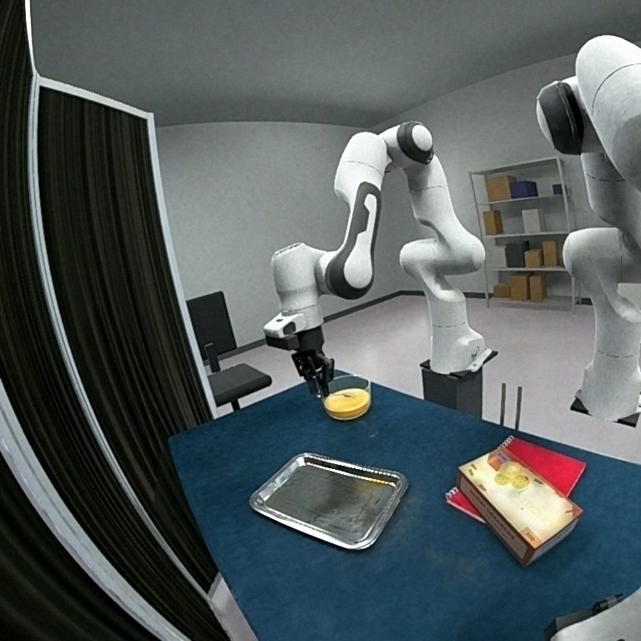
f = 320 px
> Quick check: how far is the silver tray near (315, 501) from the surface at (71, 313) (cm)? Leave out the unit.
68.3
> How much distance lies between the surface at (475, 487) and the surface at (135, 194), point to point (cm)? Leave out the unit.
114.0
> depth from camera for the surface at (71, 313)
Measure in cm. Leave out the unit.
61.1
> Need the camera-distance difference: the surface at (173, 308) minus the surface at (35, 550). Measure in cm. Leave out the unit.
88.2
> Which object has the greater depth, the surface at (135, 194) or the silver tray near (315, 501)?
surface at (135, 194)
> What's the z-distance of the surface at (433, 351) from the camera (cm)? Leave out the unit.
92.8
